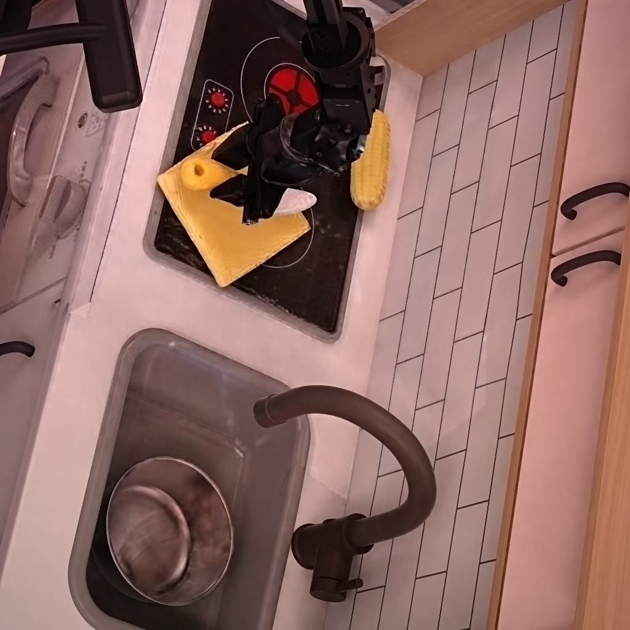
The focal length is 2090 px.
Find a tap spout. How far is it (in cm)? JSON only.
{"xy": [386, 430], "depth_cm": 150.0}
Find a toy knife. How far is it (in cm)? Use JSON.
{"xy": [202, 167], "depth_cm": 165.0}
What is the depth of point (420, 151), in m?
1.820
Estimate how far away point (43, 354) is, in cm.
161.9
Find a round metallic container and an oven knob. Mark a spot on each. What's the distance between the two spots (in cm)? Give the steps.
Round metallic container: pixel (169, 500), depth ≈ 166.8 cm
Oven knob: pixel (68, 207), depth ≈ 166.4 cm
Offset in the image plane ≈ 24.6 cm
Depth offset = 166.8 - 166.4 = 0.4 cm
Straight-line distance = √(offset in the image plane² + depth offset²) = √(24.6² + 0.4²) = 24.6 cm
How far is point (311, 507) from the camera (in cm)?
167.6
